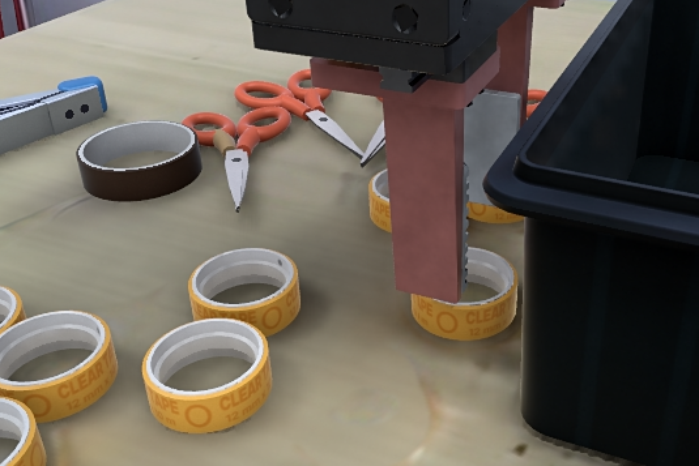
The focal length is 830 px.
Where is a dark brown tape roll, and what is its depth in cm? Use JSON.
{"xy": [137, 186], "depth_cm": 32.9}
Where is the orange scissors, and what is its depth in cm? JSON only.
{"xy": [308, 107], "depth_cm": 39.6}
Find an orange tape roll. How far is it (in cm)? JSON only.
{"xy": [3, 422], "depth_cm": 21.7}
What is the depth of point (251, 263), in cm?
27.9
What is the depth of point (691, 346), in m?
0.188
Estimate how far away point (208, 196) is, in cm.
33.6
